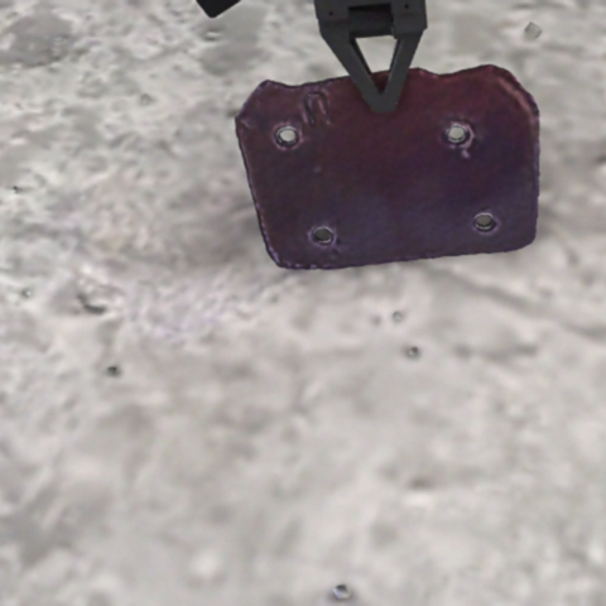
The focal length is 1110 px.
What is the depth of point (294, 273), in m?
0.831
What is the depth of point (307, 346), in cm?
79.3
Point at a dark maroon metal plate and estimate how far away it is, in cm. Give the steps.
Pixel: (383, 172)
Edge pixels: (247, 179), (538, 154)
Apparent size = sqrt((538 - 247)**2 + (179 - 154)**2) = 292 px
True size ~ 20.5 cm
Depth = focal length * true size / apparent size = 1110 * 20.5 / 292 = 77.9 cm
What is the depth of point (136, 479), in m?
0.744
